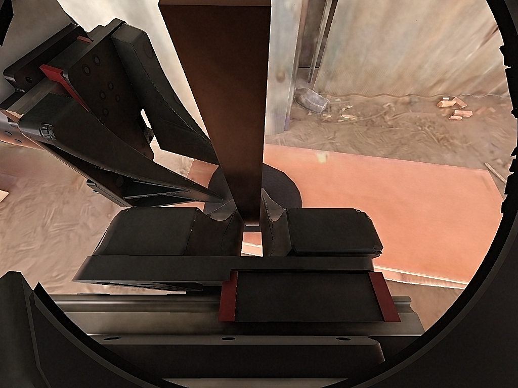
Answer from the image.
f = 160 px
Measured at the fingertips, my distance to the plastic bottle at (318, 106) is 406 millimetres.
